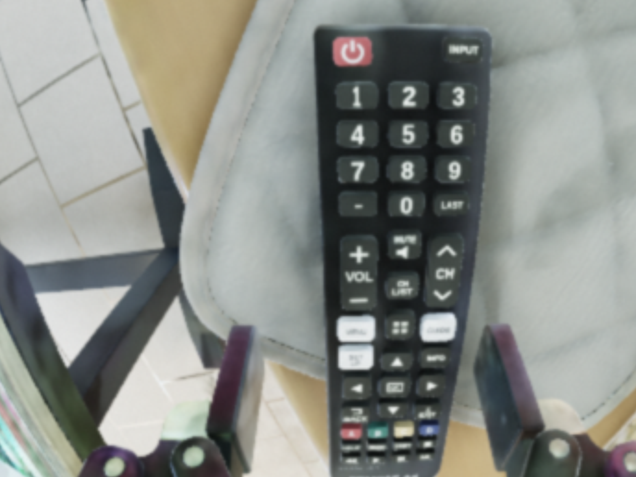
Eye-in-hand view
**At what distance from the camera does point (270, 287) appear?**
Approx. 14.7 cm.

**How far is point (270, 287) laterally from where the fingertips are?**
Left 3.2 cm.

